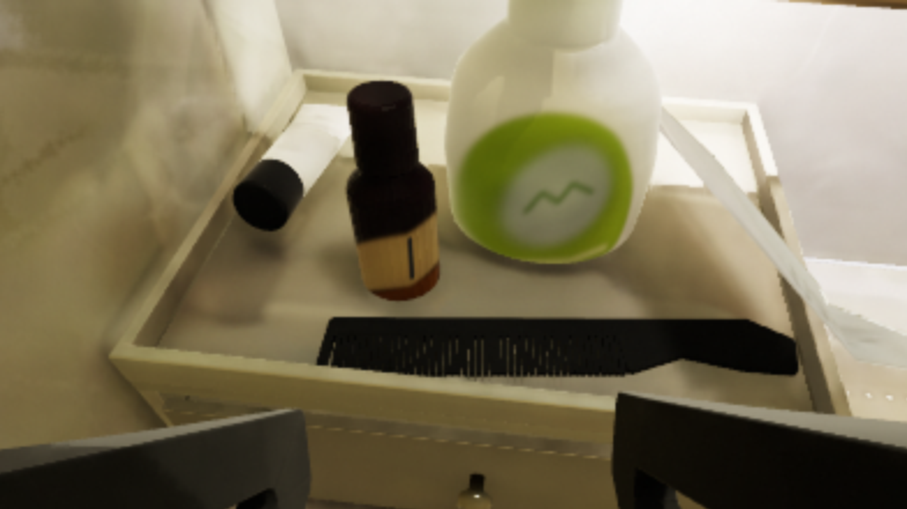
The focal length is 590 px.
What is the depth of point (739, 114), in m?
0.32
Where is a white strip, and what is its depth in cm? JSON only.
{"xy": [875, 348], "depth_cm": 17.9}
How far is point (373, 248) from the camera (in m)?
0.22
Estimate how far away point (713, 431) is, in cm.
5.5
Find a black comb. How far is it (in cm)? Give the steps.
Pixel: (743, 345)
Edge pixels: (319, 347), (795, 347)
Size in the image = 795 - 319 = 476 px
Real size ≈ 17.9 cm
Depth = focal length · real size / size in the image = 590 · 17.9 / 476 = 22.2 cm
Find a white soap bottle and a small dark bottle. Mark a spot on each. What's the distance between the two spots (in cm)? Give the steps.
White soap bottle: at (544, 139), depth ≈ 20.4 cm
Small dark bottle: at (410, 232), depth ≈ 21.1 cm
Offset across the image ≈ 5.7 cm
Depth offset = 21.1 - 20.4 = 0.7 cm
Distance = √(offset across the image² + depth offset²) = √(5.7² + 0.7²) = 5.7 cm
